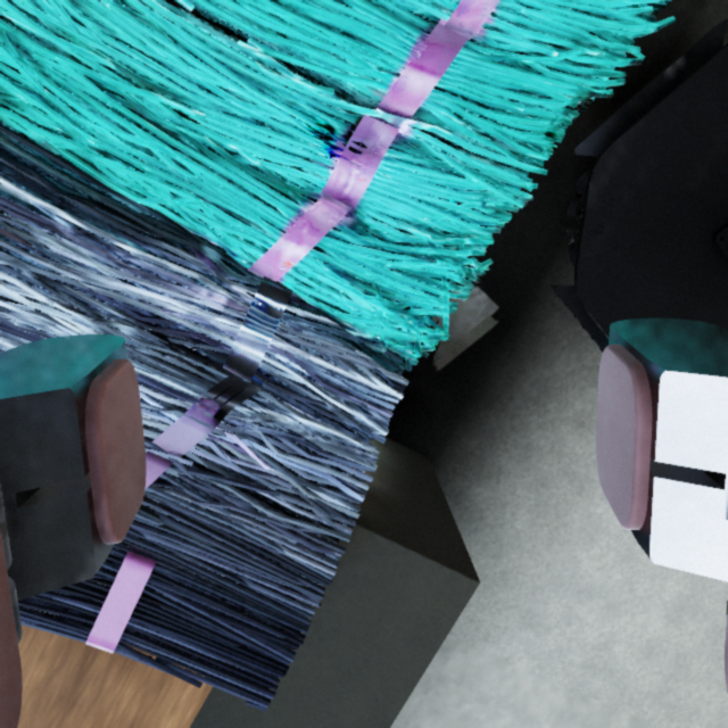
### How far is pixel [581, 678] from me, looking through this camera in m? Number only.
1.447

### Distance of pixel [361, 44] from the lens in m? Number only.
0.310

### Assess if pixel [594, 304] is at a larger distance from the camera than pixel [26, 294].
Yes.

### Please verify whether the lens is less than 0.2 m from pixel [92, 360].
Yes.

### Quick one: depth of pixel [280, 502] in m? Number only.
0.363

